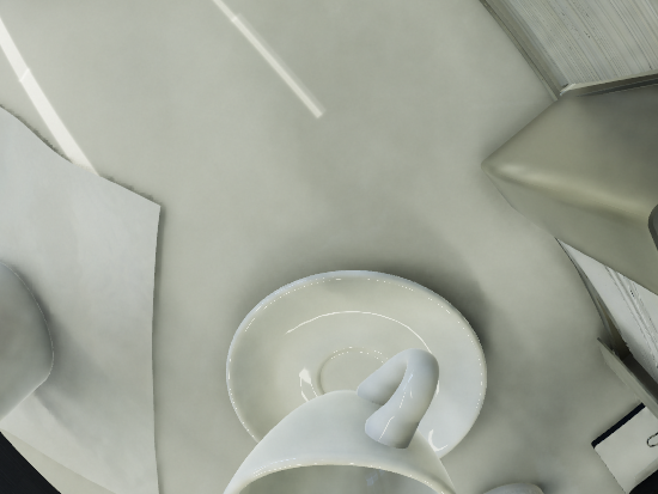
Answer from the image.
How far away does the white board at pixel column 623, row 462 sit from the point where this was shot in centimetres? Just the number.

19.4

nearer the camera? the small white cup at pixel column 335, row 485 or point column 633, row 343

small white cup at pixel column 335, row 485

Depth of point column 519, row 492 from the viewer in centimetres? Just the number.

19.9

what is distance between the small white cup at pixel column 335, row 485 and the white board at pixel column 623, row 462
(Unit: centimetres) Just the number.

21.6

